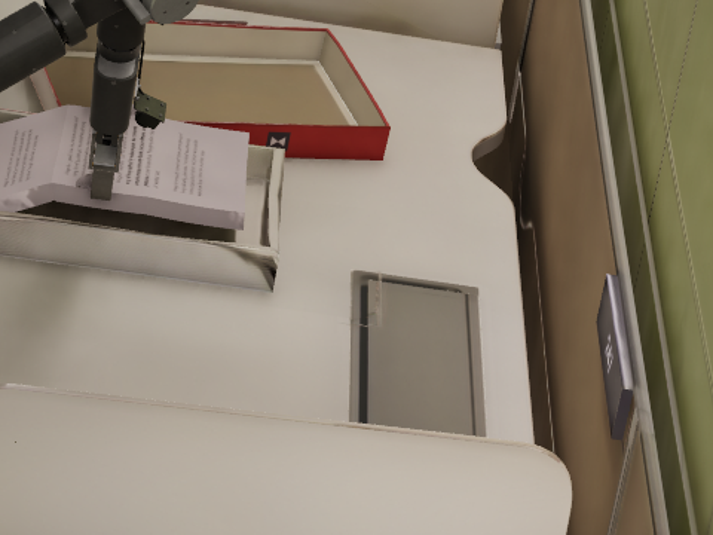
1. Where along the depth axis is the grey cable port cover @ 355,366, counting from the camera?
A) 5.8 m B) 3.4 m C) 9.8 m D) 2.0 m
B
2. Say which is more distant from the camera: the point at 507,244 or the point at 698,480.
A) the point at 698,480 B) the point at 507,244
B
3. So how far away from us is the point at 97,471 in this picture?
A) 2.0 m B) 2.9 m
B
4. Estimate how far from the lens the point at 226,477 is.
A) 8.4 m B) 4.9 m C) 2.9 m D) 14.4 m
C
5. Could you figure out which of the point at 211,290 and the point at 288,78 is farther away?
A) the point at 288,78 B) the point at 211,290
A
6. What's the range from the camera to the point at 162,138?
A) 3.6 m B) 6.6 m C) 2.0 m D) 11.9 m
A
7. How far from the point at 226,477 is the point at 162,138?
A) 0.8 m B) 0.4 m
A
8. Length of the straight line joining the point at 698,480 and the grey cable port cover @ 355,366?
A) 3.3 m B) 1.2 m C) 2.0 m D) 0.7 m
D
